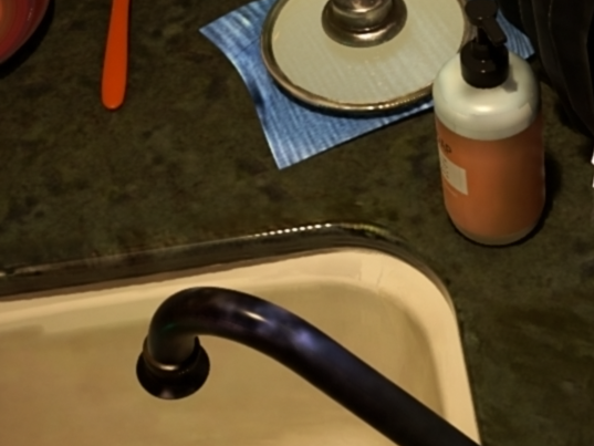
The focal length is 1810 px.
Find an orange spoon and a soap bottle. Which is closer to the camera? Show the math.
Orange spoon: pixel (114, 90), depth: about 127.2 cm
Soap bottle: pixel (466, 116), depth: about 107.8 cm
Comparison: 107.8 < 127.2
Answer: soap bottle
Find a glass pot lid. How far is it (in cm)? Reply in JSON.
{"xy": [399, 9], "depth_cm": 127.1}
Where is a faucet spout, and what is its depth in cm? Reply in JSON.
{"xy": [333, 364], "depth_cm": 80.1}
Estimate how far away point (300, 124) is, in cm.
124.4
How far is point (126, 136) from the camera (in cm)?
124.9
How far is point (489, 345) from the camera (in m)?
1.105
